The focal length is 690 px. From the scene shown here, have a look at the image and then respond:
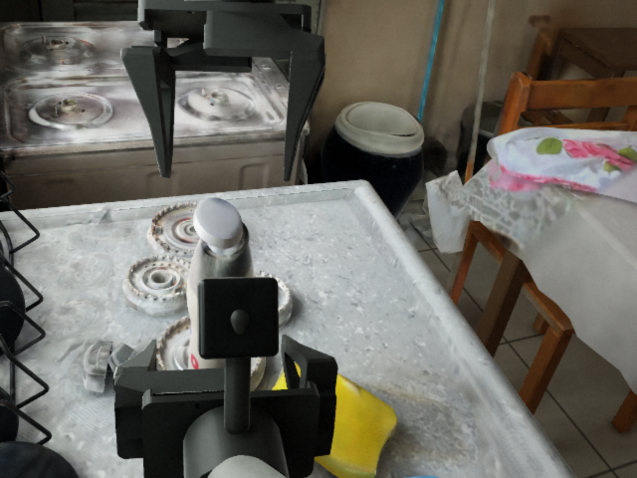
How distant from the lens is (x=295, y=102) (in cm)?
41.3

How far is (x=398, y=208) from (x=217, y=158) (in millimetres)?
1245

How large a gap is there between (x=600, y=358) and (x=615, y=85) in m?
0.848

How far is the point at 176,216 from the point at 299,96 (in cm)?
37.0

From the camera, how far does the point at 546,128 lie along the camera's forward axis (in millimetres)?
1374

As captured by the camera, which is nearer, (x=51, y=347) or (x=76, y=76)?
(x=51, y=347)

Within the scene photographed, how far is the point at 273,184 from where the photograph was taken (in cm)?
120.2

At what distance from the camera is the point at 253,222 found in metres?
0.783

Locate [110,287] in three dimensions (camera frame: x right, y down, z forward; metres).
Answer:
(-0.200, 0.047, 0.670)

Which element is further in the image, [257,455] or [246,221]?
[246,221]

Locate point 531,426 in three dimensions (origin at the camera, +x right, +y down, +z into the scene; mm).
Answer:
(180, 158, 584)

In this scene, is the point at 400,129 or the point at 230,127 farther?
the point at 400,129

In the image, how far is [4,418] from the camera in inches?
19.87

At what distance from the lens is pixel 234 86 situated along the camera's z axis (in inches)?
49.78

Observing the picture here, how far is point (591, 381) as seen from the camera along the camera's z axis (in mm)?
1930

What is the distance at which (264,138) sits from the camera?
1140 millimetres

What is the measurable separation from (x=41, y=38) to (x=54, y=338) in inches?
34.93
